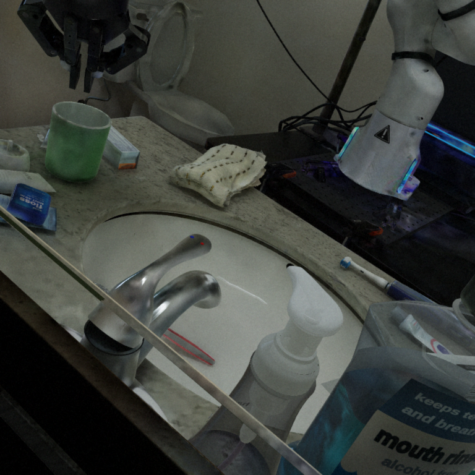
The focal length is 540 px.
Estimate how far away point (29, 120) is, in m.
2.43
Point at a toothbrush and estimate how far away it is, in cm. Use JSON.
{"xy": [188, 347], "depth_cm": 71.2}
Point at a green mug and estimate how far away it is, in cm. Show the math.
Location: (76, 161)
Edges: (66, 179), (85, 103)
Size in the image = √((85 - 66)² + (179 - 103)²) = 78 px
Physical size ≈ 11.0 cm
Depth = focal length · physical size / size in the image = 540 · 11.0 / 78 = 76.2 cm
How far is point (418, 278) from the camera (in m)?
0.95
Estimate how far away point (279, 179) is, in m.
1.10
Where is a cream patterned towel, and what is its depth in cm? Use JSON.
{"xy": [233, 171], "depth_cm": 84.6}
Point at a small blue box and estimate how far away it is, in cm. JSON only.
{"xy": [34, 213], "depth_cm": 58.9}
